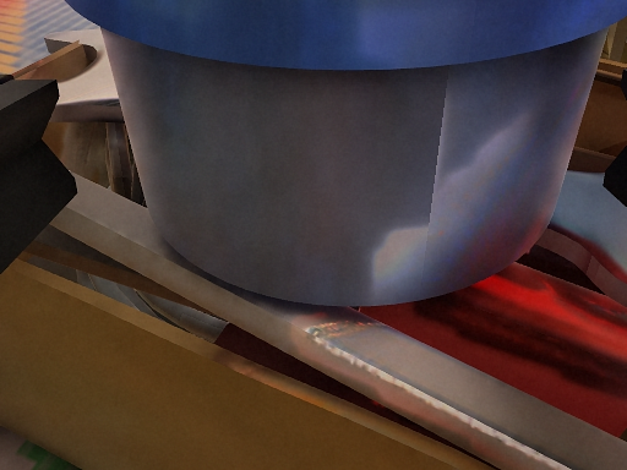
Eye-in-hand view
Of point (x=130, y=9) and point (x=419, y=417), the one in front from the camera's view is point (x=130, y=9).
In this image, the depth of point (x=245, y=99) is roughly 9 centimeters.
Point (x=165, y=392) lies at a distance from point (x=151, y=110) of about 5 centimeters.
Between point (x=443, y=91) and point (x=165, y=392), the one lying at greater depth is point (x=165, y=392).
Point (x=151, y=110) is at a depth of 10 centimeters.
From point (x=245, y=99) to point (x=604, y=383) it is 8 centimeters.
